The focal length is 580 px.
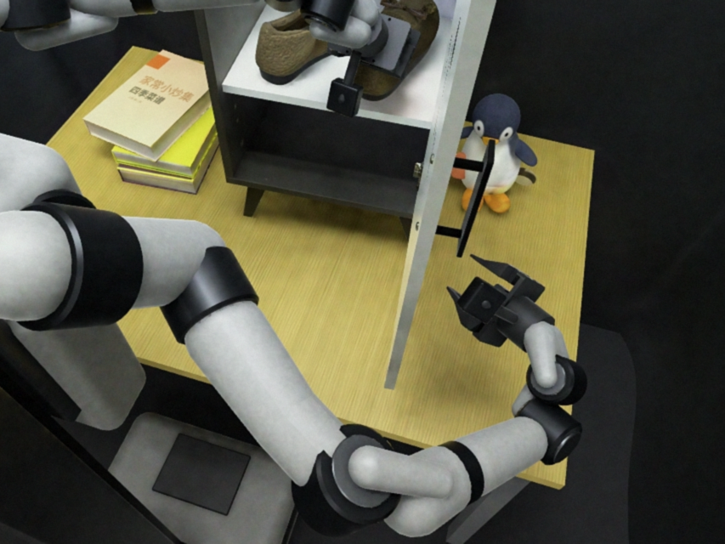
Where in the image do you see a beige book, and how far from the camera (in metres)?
[151,98], 1.224 metres

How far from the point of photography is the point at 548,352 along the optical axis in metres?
0.689

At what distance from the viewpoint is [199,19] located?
0.826m

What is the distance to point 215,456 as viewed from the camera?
57.49 inches

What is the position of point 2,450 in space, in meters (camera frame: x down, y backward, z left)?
(0.178, -0.574, 0.358)

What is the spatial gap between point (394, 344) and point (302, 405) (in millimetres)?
251

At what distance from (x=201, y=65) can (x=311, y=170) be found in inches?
16.38

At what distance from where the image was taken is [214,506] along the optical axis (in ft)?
4.573

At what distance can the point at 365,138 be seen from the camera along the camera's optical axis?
117.1 cm

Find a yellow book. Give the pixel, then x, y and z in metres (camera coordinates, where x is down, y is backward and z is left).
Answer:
(192,141), at (-0.274, -1.220, 0.358)

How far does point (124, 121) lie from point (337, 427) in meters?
0.916

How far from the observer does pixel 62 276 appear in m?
0.401

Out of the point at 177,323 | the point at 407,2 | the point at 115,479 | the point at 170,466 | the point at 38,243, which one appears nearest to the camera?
the point at 38,243

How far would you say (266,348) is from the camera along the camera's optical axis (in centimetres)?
53.1

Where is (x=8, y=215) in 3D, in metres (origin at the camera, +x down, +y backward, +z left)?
(-0.039, -0.396, 0.244)

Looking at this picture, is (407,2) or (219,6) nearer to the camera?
(219,6)

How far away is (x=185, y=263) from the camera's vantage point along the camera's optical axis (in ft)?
1.704

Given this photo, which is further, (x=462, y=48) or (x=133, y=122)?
(x=133, y=122)

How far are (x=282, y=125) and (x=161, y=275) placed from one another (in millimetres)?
749
